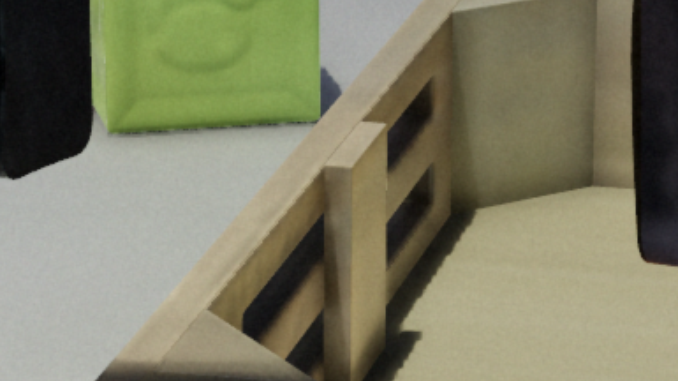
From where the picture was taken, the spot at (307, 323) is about 0.79 meters away.
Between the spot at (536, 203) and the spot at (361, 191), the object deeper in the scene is the spot at (536, 203).
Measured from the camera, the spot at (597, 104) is 0.93 meters away.
